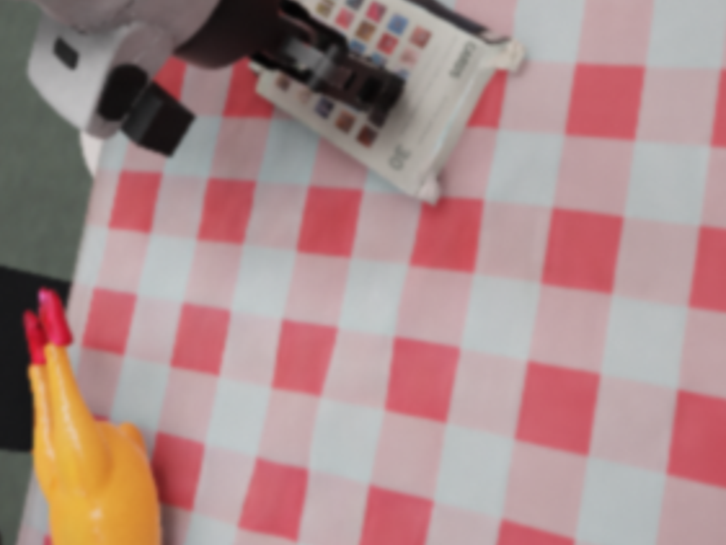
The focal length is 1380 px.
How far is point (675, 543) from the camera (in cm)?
64.1
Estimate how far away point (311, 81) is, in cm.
70.5
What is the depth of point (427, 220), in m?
0.773
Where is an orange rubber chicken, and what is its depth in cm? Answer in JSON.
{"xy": [94, 481], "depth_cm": 79.7}
